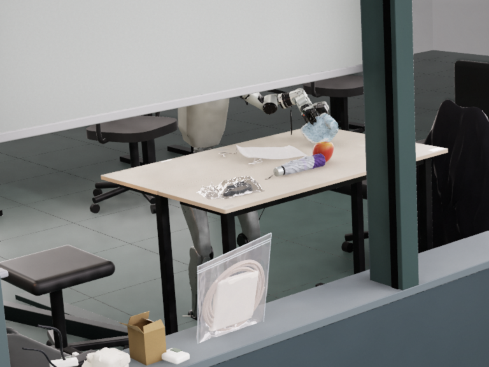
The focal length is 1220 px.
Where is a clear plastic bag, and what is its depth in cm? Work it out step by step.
Location: (246, 187)
Endpoints: (198, 193), (258, 183)
Size in the image = sqrt((258 - 198)^2 + (193 - 183)^2) = 61 px
Real size: about 22.2 cm
Depth = focal length * real size / size in the image = 1220 * 22.2 / 61 = 444.0 cm
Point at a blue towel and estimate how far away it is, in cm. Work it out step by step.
Location: (315, 135)
Endpoints: (309, 140), (332, 117)
Size in the image = sqrt((332 - 309)^2 + (140 - 117)^2) = 33 px
Real size: about 13.5 cm
Depth = focal length * real size / size in the image = 1220 * 13.5 / 33 = 499.1 cm
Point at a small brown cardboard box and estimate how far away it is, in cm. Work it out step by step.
Location: (142, 350)
Endpoints: (138, 314), (154, 363)
Size in the image = sqrt((154 - 138)^2 + (363 - 314)^2) = 52 px
Real size: about 15.9 cm
Depth = focal length * real size / size in the image = 1220 * 15.9 / 52 = 373.0 cm
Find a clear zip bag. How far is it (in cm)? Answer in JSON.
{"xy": [240, 273], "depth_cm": 392.2}
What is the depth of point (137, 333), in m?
3.784
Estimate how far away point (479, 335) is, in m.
4.610
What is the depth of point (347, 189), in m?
5.679
